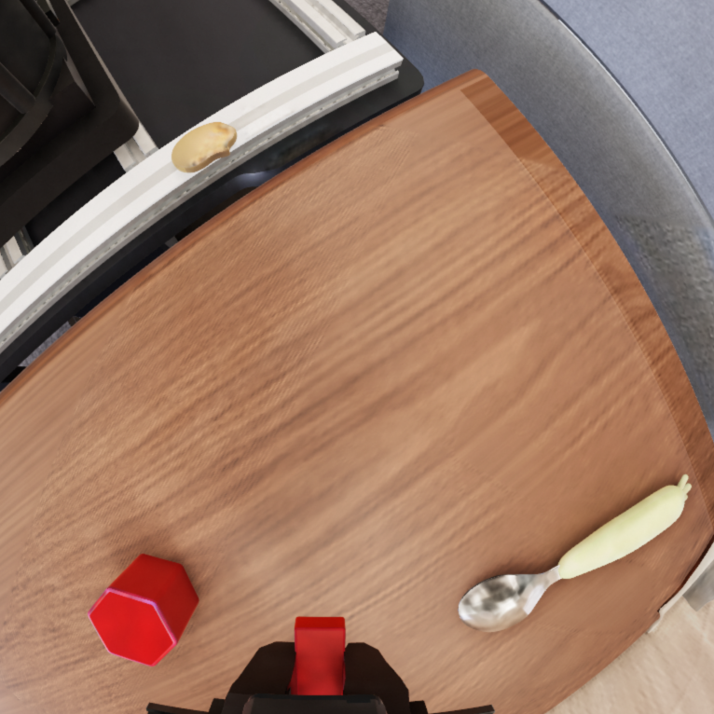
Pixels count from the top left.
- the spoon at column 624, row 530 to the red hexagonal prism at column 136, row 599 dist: 23.0 centimetres.
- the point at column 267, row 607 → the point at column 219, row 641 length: 3.5 centimetres.
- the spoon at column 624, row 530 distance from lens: 19.0 centimetres.
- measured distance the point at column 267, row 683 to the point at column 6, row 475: 17.7 centimetres.
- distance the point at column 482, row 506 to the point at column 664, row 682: 16.8 centimetres.
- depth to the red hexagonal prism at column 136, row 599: 14.2 centimetres.
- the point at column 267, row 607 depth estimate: 18.6 centimetres.
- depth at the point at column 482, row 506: 19.6 centimetres.
